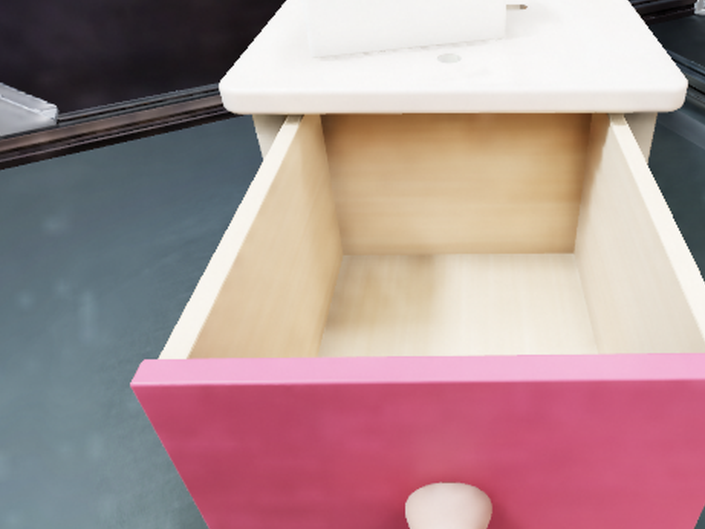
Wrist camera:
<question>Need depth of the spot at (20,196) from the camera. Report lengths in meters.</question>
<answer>Relative to the camera, the spot at (20,196) sits at a depth of 0.353 m.</answer>
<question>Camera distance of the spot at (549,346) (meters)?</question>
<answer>The distance from the camera to the spot at (549,346) is 0.205 m.</answer>
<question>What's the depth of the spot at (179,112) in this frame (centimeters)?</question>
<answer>From the viewpoint of this photo, the spot at (179,112) is 38.1 cm away.</answer>
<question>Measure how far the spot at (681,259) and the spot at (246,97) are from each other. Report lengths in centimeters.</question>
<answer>The spot at (681,259) and the spot at (246,97) are 13.3 cm apart.</answer>
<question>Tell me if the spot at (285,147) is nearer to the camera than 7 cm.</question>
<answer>No</answer>
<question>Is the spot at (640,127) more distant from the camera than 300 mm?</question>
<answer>No</answer>
